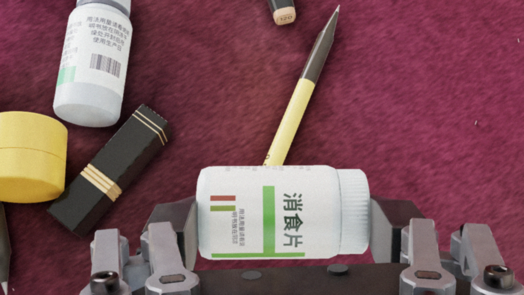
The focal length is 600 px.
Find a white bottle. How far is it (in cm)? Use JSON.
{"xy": [105, 55], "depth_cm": 30.1}
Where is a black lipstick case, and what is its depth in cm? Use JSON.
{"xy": [85, 210], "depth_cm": 28.8}
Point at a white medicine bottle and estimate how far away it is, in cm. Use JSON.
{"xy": [249, 197], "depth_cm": 20.5}
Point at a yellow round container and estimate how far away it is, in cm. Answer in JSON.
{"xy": [14, 136], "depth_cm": 27.7}
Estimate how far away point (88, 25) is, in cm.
30.4
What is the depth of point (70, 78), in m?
0.29
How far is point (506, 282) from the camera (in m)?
0.12
